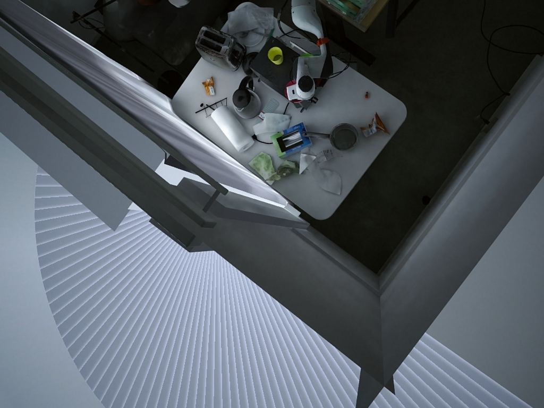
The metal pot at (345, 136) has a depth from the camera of 8.7 ft.
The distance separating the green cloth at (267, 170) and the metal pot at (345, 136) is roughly 1.6 ft.
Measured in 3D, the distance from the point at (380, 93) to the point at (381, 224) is 3.4 ft.
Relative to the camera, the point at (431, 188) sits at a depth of 10.7 ft.
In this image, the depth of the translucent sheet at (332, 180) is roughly 8.7 ft.
